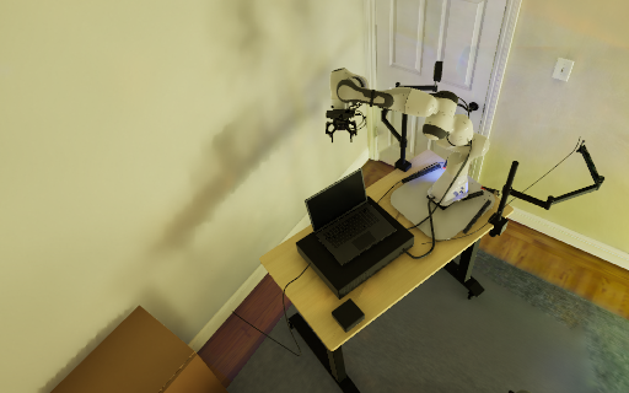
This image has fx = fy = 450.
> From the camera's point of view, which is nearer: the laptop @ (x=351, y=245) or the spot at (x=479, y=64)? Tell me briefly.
Looks like the laptop @ (x=351, y=245).
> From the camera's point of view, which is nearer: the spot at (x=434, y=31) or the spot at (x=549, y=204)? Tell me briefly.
Looks like the spot at (x=549, y=204).
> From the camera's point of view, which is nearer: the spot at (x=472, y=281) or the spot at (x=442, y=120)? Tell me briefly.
Looks like the spot at (x=442, y=120).
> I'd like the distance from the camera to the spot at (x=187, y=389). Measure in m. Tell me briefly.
2.20 m from the camera.
